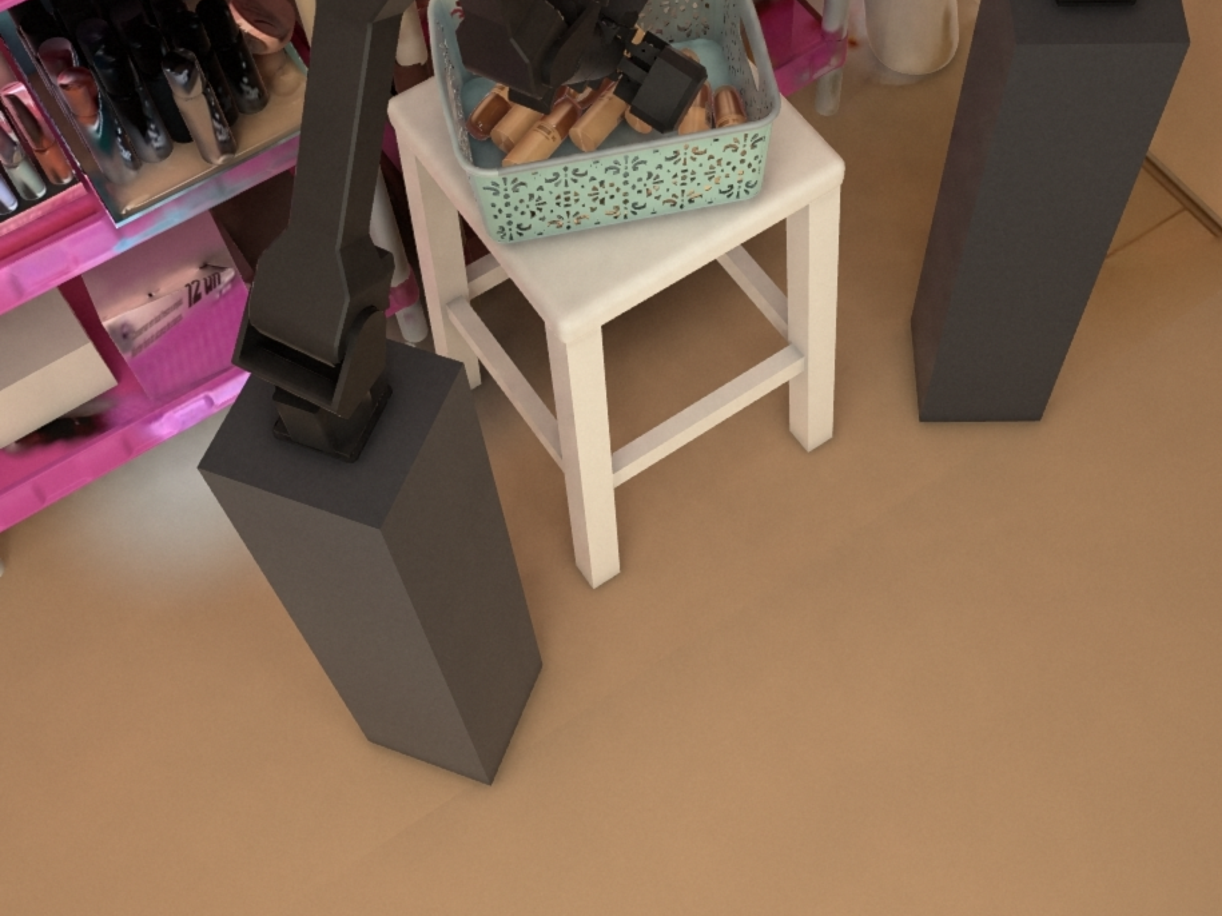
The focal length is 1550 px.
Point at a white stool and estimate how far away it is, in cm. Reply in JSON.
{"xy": [663, 253], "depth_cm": 131.3}
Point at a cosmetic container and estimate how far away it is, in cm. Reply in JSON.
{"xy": [116, 148], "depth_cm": 139.6}
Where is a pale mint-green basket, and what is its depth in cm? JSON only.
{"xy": [508, 220], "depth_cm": 128.3}
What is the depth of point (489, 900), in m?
1.55
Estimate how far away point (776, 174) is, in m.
1.35
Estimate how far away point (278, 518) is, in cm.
110.7
